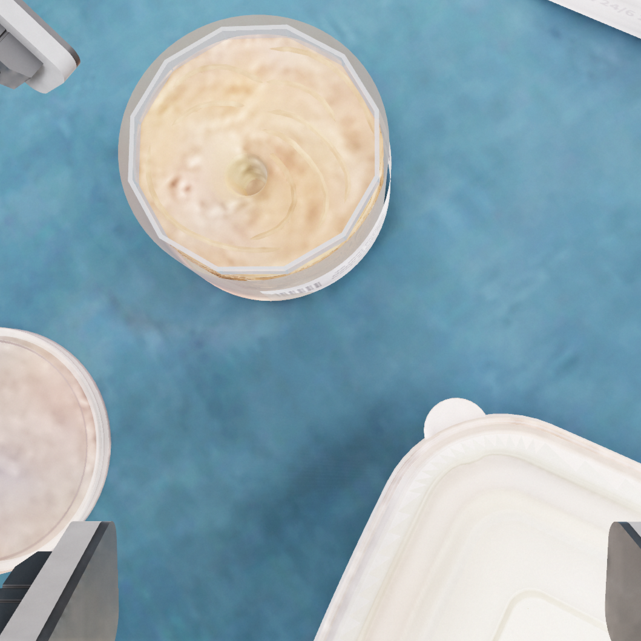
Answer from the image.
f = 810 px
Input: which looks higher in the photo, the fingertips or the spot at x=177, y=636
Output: The fingertips are higher in the photo.
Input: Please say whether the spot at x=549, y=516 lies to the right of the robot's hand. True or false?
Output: true
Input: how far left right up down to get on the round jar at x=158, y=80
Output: 5.6 cm to the left and 9.4 cm up, then it's aligned.
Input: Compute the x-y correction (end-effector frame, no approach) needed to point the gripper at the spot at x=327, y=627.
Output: The offset is 0.4 cm to the left and 5.4 cm down.
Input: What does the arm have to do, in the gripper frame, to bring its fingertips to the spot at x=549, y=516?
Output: In the tool frame, the offset from the fingertips to the spot at x=549, y=516 is 5.5 cm to the right, 2.3 cm down and 6.5 cm forward.
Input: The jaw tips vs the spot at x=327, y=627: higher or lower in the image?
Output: The jaw tips are higher in the image.
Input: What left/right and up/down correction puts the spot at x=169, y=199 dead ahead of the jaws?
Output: Translate 5.2 cm to the left and 5.7 cm up.
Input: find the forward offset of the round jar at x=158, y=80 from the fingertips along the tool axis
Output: Roughly 12.0 cm.
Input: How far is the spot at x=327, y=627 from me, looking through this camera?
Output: Approximately 21.7 cm.
